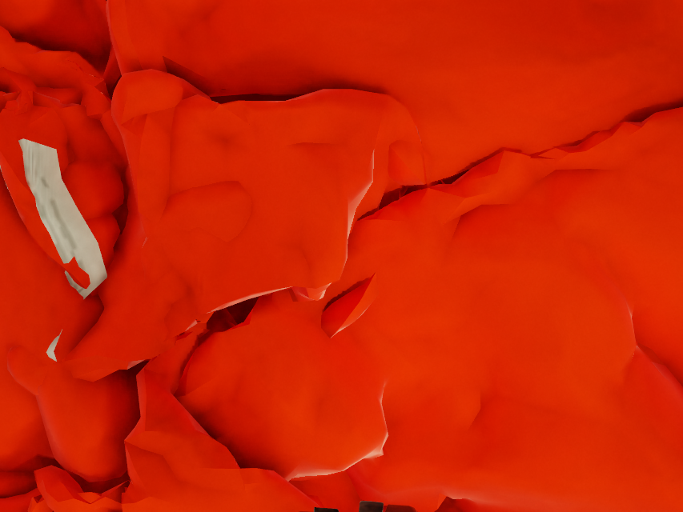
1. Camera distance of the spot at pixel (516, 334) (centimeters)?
13.0
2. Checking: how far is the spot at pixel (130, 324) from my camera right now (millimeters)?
114
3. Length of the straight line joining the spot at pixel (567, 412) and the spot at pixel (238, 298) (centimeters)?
5.3
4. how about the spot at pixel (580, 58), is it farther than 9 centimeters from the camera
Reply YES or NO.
YES
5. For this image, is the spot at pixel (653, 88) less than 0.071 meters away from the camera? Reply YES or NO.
NO
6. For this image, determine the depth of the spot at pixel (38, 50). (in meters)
0.120
